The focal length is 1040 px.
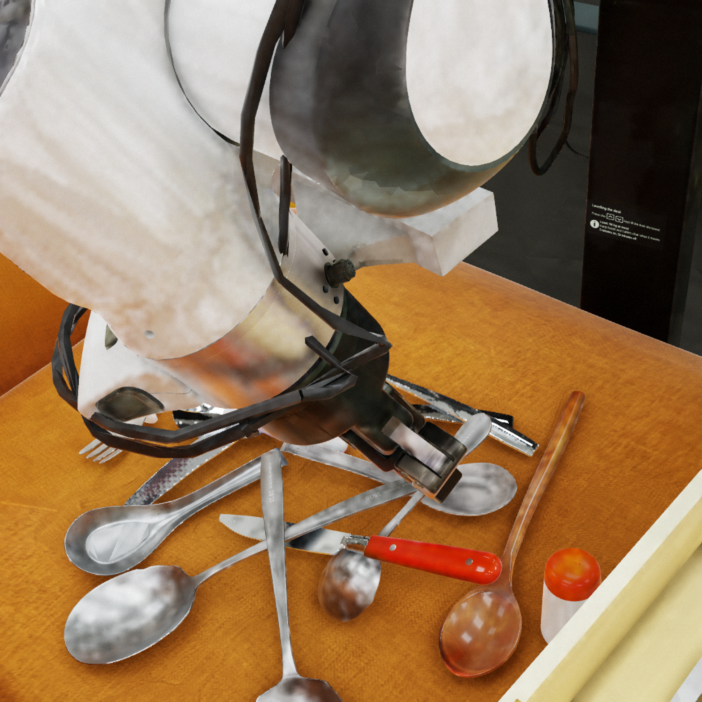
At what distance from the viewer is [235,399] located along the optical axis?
43.4cm

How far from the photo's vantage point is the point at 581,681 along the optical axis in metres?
0.412

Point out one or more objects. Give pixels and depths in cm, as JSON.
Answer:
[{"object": "wooden spoon", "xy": [468, 635], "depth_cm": 57.4}, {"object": "silver serving spoon", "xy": [312, 690], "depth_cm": 55.0}, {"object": "red handled utensil", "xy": [312, 541], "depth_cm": 61.1}, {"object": "cable", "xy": [570, 92], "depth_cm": 75.9}]

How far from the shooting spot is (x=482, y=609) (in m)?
0.584

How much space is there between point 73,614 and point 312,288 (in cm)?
30.3

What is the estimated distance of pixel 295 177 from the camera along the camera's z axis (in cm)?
49.4

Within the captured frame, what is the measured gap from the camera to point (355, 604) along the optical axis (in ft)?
1.909

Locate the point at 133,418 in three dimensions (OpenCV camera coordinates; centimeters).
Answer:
(-9.8, 3.0, 46.7)

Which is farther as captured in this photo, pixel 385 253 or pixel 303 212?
pixel 303 212

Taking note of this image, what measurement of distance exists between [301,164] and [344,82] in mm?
44

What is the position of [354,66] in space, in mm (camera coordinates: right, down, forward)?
(1, -82, 298)

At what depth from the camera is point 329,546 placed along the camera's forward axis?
1.974ft

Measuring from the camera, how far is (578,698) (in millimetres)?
412

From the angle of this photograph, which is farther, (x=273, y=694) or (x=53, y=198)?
(x=273, y=694)

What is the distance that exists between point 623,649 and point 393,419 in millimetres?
144

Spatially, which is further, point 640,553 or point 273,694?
point 273,694

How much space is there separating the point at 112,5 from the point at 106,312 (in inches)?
4.39

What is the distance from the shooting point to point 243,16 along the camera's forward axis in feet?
1.080
